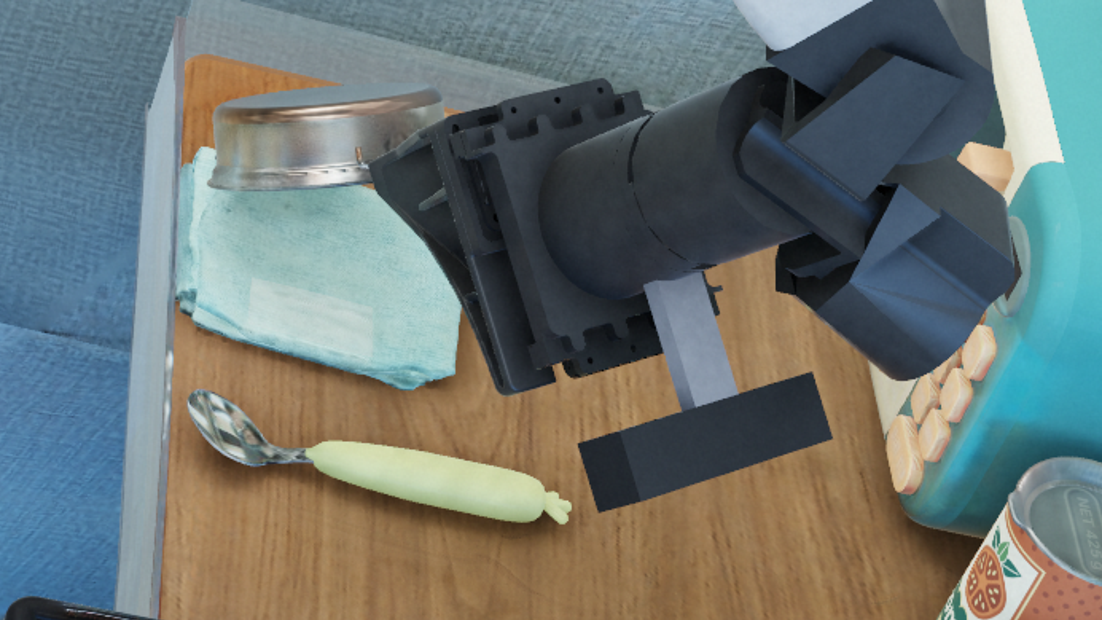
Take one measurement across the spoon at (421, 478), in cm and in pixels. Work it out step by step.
Actual size ≈ 14.6 cm
Endpoints: (191, 417), (568, 517)
Size in the image = sqrt((568 - 191)^2 + (517 - 417)^2) = 390 px
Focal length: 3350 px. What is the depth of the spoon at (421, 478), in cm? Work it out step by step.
Depth = focal length * actual size / size in the image = 3350 * 14.6 / 390 = 125.4 cm
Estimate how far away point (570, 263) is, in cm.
116.4
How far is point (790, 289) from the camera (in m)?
1.141
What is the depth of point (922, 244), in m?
1.118
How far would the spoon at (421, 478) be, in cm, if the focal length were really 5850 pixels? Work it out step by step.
Depth = focal length * actual size / size in the image = 5850 * 14.6 / 390 = 219.0 cm
